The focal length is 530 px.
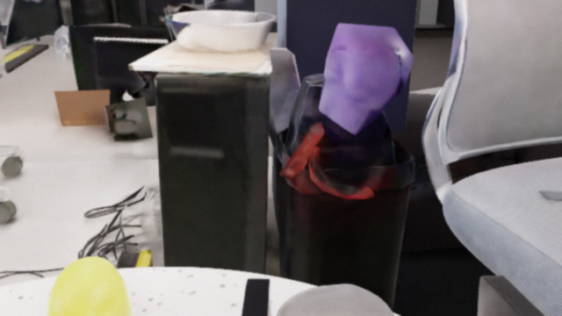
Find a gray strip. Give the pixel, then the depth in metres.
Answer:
(551, 195), 0.661 metres

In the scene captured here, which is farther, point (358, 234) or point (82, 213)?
point (82, 213)

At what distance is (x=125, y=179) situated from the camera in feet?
5.975

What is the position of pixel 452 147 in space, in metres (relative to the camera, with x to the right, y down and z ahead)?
(0.238, -0.015, 0.738)

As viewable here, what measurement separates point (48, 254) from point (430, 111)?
1101mm

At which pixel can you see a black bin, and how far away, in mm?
(331, 154), 889 mm

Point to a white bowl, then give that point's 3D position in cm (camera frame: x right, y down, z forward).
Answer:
(226,31), at (-10.2, -23.7, 99.4)

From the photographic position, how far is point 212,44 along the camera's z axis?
101.3 cm

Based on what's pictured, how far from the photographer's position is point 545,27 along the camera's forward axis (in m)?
0.734

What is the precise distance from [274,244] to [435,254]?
0.418 m

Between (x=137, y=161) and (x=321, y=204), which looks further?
(x=137, y=161)

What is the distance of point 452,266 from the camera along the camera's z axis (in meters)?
1.323

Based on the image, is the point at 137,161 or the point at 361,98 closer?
the point at 361,98

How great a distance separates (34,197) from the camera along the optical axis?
66.50 inches

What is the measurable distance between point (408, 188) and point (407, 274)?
1.525 ft

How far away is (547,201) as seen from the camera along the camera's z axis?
0.651 meters

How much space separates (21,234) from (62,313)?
54.53 inches

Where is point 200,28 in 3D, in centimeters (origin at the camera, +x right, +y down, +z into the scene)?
(-15.0, -24.1, 99.3)

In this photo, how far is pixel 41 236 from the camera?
57.68 inches

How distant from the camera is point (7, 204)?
1.517 metres
